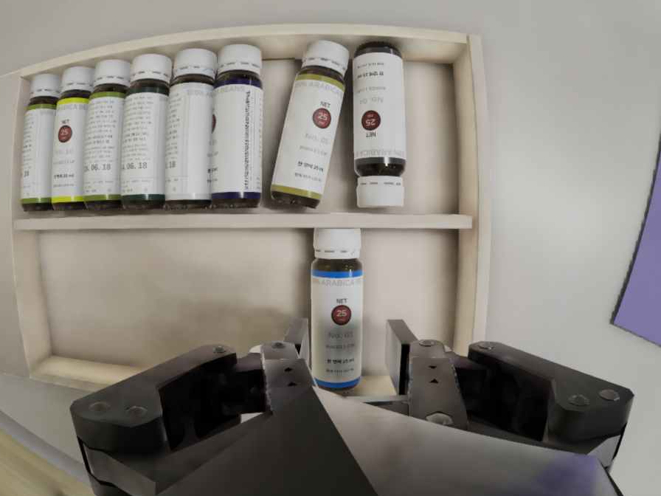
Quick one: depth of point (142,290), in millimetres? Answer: I'd estimate 193 millimetres.
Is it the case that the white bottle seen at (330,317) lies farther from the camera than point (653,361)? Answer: No
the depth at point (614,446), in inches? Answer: 2.6 inches.
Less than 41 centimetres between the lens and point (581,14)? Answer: Yes
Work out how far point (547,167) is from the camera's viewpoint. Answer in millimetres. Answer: Somewhere near 191 millimetres.
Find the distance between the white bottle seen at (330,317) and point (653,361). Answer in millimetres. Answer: Approximately 242 millimetres.
